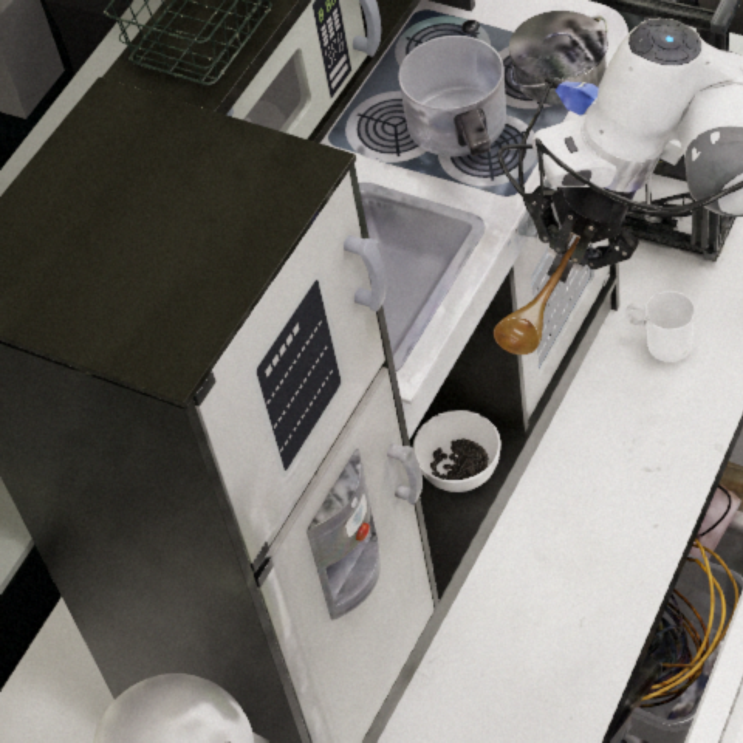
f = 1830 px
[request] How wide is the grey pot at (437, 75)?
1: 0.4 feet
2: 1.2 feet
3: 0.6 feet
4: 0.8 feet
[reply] 1
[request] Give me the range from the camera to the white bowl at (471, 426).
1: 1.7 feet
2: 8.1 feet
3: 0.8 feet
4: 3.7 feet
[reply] 2
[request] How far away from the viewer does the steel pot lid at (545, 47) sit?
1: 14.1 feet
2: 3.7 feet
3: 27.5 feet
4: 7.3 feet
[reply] 4
